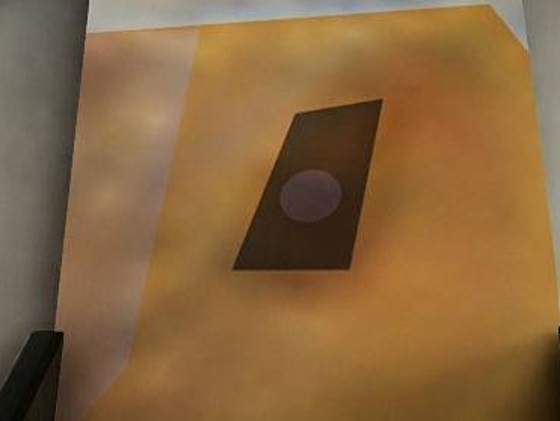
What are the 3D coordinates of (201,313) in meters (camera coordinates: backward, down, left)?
(-0.189, 0.017, 0.013)

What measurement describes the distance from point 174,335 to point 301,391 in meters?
0.023

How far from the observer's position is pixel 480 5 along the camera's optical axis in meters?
0.217

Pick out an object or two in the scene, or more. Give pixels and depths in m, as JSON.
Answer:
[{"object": "small orange printed box", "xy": [305, 233], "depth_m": 0.195}]

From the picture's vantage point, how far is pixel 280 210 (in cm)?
19.8

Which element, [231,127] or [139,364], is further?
[231,127]

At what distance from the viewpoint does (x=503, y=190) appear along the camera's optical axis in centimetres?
19.8

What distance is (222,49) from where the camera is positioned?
21.4 cm

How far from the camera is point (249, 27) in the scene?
0.216 m

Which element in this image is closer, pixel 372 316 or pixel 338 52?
pixel 372 316

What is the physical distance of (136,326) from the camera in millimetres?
188

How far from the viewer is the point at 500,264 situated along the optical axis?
0.627 feet

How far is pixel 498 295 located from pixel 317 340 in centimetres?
3.1

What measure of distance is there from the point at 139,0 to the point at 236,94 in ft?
0.094

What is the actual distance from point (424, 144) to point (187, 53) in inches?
1.87

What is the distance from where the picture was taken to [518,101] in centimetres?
20.6

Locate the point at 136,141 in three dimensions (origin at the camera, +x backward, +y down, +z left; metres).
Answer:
(-0.205, -0.012, 0.025)
